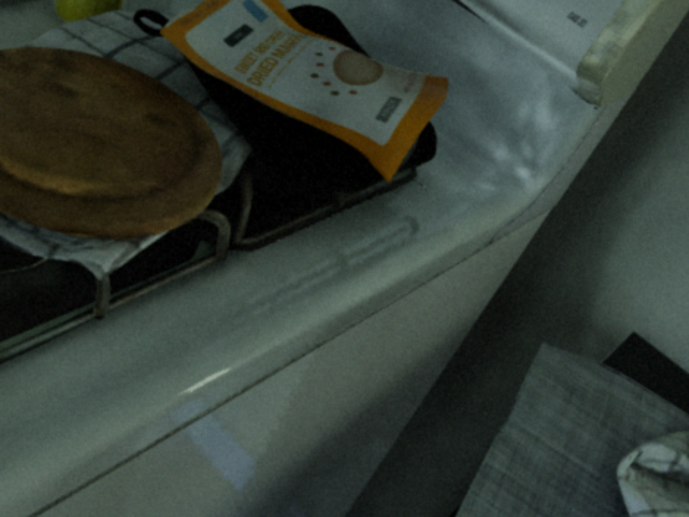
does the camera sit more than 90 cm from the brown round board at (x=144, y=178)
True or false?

False

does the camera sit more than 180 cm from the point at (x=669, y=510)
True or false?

False

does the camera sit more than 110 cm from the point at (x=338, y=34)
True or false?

False

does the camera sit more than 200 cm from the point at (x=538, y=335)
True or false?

False

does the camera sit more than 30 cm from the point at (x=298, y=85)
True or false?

True

